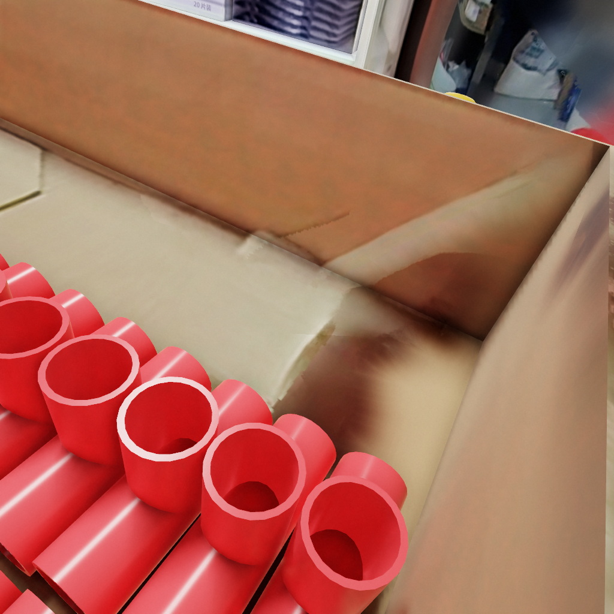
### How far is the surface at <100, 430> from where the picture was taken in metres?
Looks like 0.109 m.

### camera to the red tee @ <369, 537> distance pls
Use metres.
About 0.108 m.

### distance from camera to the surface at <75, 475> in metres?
Maybe 0.114 m.

